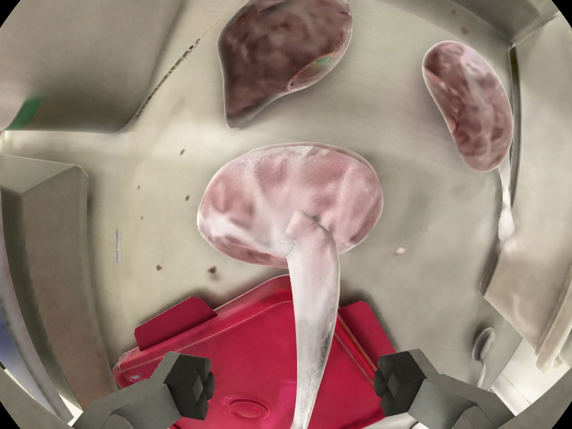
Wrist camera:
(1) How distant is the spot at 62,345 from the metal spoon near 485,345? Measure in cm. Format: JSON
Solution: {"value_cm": 44.4}
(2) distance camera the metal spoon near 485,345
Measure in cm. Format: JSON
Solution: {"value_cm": 18.0}
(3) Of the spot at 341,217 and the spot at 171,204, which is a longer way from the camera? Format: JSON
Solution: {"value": "spot at 171,204"}
